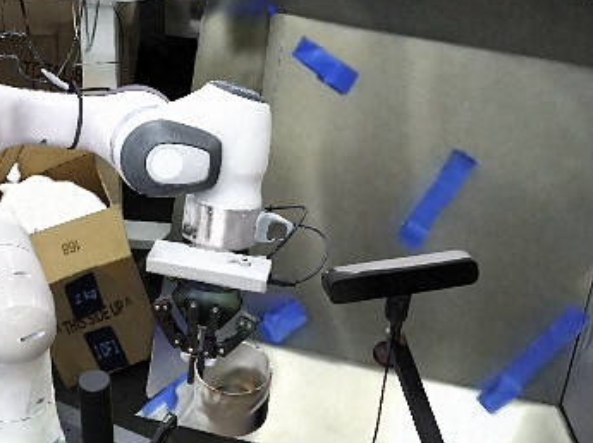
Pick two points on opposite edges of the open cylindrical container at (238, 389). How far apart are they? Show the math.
Actual span ≈ 8.9 cm
Endpoints: (194, 389), (269, 389)
Span in the image = 269 - 194 = 75 px
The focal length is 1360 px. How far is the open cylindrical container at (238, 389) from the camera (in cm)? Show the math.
Depth = focal length * actual span / span in the image = 1360 * 8.9 / 75 = 161.4 cm
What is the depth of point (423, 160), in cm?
284.1
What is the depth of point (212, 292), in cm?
158.4
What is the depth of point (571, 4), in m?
2.525
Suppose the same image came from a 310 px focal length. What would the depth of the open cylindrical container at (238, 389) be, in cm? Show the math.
Depth = focal length * actual span / span in the image = 310 * 8.9 / 75 = 36.8 cm
